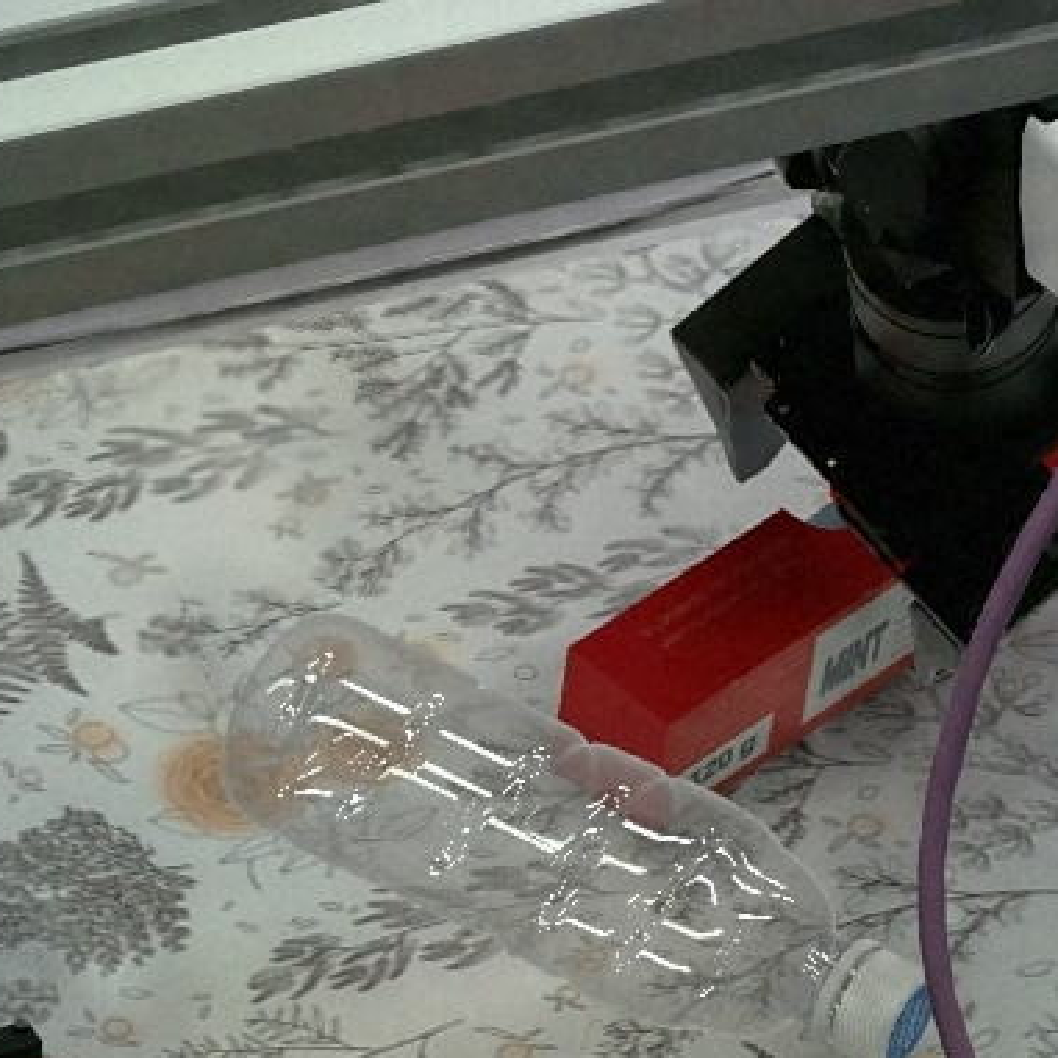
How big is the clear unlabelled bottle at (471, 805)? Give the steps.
Actual size ≈ 18.8 cm
Opposite edges: (241, 690), (843, 991)
Apparent size = √((843 − 241)² + (991 − 690)²) = 673 px
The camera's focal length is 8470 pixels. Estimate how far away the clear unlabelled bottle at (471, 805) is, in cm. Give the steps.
Depth = focal length × actual size ÷ apparent size = 8470 × 18.8 ÷ 673 = 236.6 cm
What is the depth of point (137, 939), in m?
2.32
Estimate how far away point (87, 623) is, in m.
2.41
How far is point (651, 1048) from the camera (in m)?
2.30
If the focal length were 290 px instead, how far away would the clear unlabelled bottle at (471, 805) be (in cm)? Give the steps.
Depth = focal length × actual size ÷ apparent size = 290 × 18.8 ÷ 673 = 8.1 cm
